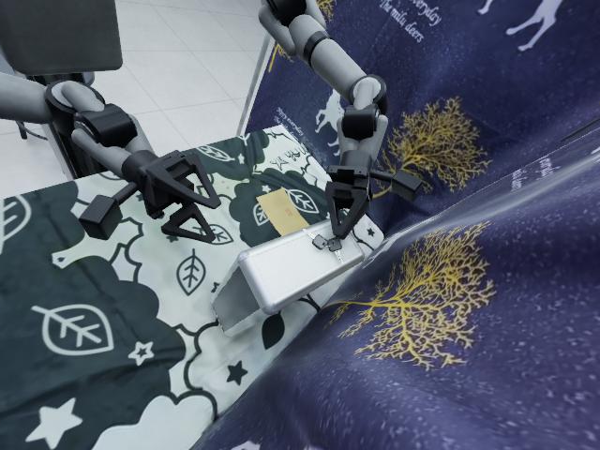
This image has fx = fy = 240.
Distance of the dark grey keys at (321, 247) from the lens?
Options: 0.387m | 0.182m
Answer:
0.387m
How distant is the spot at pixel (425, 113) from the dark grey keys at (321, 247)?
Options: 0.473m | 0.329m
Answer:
0.473m
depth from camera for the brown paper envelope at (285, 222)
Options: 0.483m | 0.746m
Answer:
0.746m
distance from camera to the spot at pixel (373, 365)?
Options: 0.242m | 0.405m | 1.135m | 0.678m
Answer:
0.242m
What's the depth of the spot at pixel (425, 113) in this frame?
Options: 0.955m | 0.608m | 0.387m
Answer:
0.608m
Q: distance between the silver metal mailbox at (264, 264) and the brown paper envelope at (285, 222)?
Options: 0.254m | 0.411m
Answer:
0.411m
